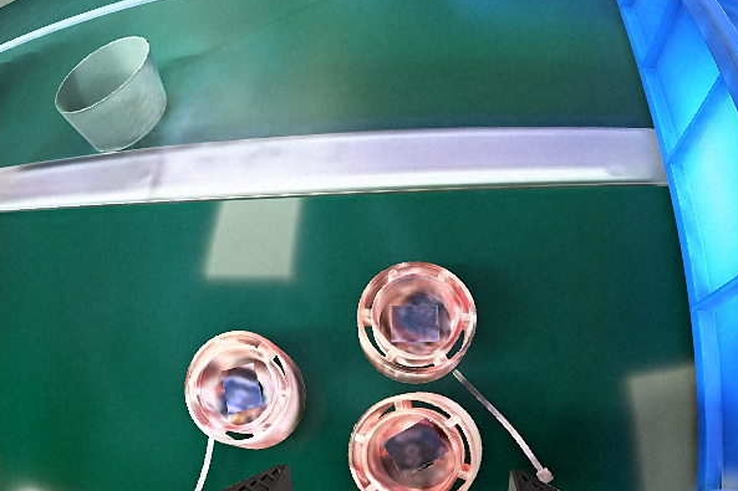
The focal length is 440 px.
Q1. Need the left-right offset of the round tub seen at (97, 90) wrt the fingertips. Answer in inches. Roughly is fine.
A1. left 11 in

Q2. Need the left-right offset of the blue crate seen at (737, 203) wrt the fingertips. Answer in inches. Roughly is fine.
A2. right 7 in

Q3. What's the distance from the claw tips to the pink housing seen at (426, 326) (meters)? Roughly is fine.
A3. 0.08 m

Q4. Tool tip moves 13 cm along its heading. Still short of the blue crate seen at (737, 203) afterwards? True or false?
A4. false

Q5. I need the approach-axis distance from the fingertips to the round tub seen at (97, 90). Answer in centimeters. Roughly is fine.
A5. 18 cm

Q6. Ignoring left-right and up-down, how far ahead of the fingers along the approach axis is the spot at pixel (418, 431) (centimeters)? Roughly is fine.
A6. 4 cm

